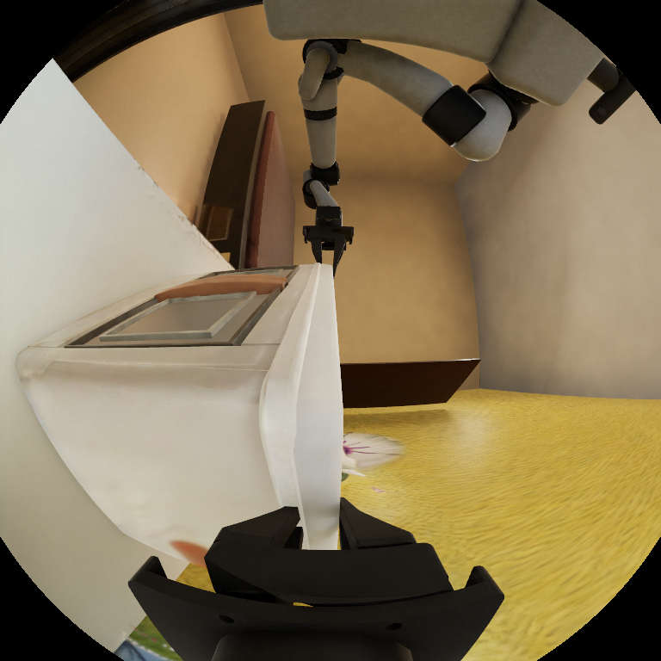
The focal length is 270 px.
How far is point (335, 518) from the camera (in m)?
0.120
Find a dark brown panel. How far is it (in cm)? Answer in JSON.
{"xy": [362, 386], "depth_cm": 196.8}
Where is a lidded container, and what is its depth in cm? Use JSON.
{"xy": [319, 431], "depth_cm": 9.6}
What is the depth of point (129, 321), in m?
0.205
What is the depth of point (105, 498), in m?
0.169
